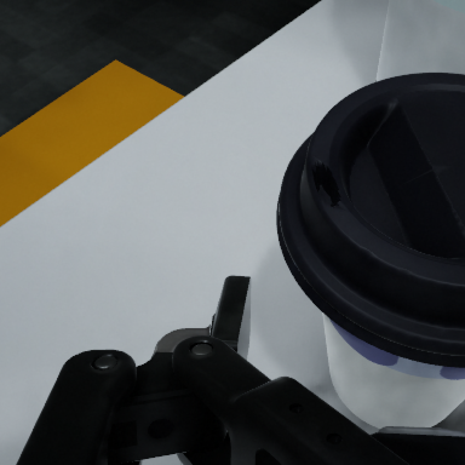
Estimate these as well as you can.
quick check: the surface at (x=181, y=130) left or right of the tool tip left
What's the approach-axis offset to the surface at (x=273, y=79) from the fingertips, in inches? Just the number. 6.8
Is the surface at (x=273, y=79) found on the right side of the jaws from the camera's view? True or false? false
What's the image-vertical offset of the surface at (x=181, y=130) from the gripper's line in the wrist camera, in inches? Just the number. Count up as positive. +1.1
